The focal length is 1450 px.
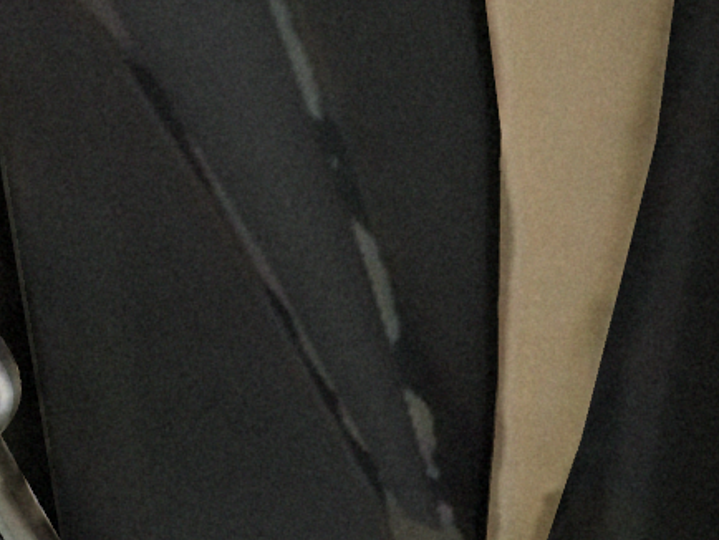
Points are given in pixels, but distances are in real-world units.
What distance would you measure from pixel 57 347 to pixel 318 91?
1.67 inches

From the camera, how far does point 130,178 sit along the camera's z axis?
0.139m

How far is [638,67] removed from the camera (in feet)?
0.424

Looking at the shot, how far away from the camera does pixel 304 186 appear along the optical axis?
0.139 metres

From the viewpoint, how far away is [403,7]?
12.9 centimetres

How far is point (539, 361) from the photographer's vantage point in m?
0.148

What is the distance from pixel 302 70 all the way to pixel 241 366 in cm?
3.5

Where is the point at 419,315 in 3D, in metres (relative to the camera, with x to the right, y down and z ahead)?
(0.006, 0.005, 0.147)

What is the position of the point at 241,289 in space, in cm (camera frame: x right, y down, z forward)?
(-1.2, 0.2, 14.6)

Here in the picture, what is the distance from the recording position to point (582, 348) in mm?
147

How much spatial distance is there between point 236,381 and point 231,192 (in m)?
0.023

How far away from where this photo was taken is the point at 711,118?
5.29 inches

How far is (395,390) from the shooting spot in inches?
6.01

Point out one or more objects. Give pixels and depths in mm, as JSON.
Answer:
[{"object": "beige tapered strip", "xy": [590, 48], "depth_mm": 128}]

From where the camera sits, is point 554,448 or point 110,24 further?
point 554,448

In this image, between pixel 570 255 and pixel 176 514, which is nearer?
pixel 570 255

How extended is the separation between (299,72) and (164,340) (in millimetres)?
34
